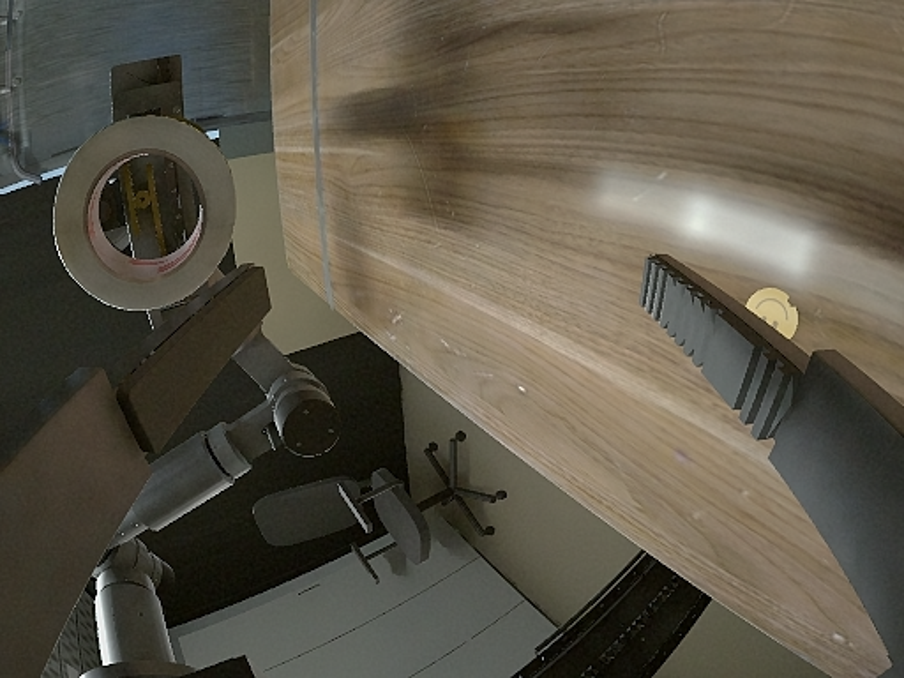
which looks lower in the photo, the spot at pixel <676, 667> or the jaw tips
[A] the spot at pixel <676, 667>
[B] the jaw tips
A

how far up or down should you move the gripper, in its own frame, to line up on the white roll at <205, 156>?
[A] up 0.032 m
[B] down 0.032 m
A

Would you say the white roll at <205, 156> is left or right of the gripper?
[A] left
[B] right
A

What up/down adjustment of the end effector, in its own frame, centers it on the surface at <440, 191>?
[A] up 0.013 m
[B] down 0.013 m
B

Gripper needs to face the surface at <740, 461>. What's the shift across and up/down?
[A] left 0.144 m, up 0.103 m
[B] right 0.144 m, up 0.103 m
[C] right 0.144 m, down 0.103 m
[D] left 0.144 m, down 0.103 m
C

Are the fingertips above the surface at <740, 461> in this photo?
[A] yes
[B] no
A

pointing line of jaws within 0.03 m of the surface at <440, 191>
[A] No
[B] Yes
B

